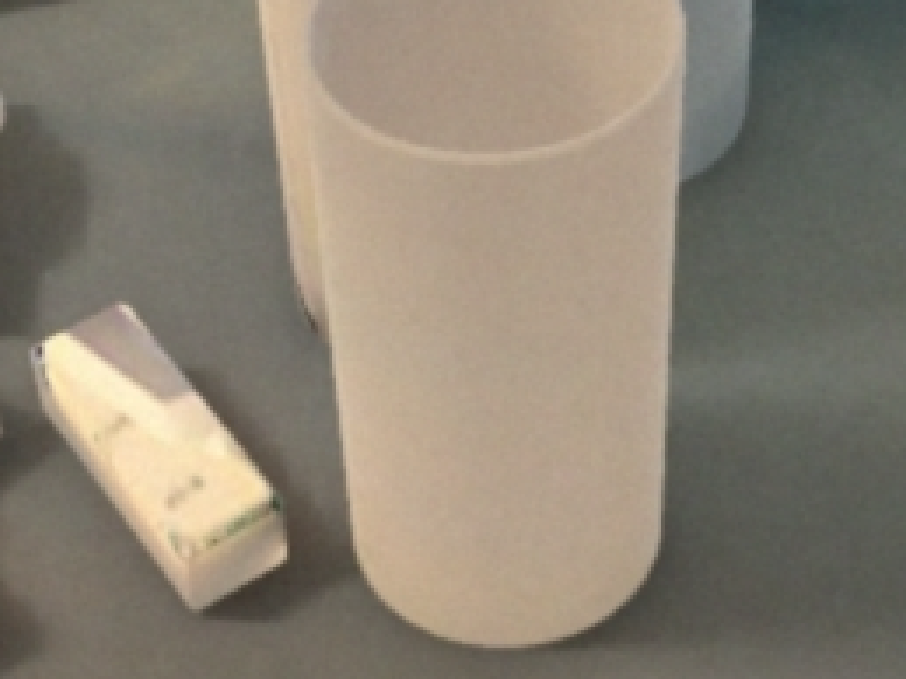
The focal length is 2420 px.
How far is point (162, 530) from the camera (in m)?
0.607
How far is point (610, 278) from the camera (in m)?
0.519
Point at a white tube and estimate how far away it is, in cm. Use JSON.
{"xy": [505, 33], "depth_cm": 56.1}
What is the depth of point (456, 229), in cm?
49.8
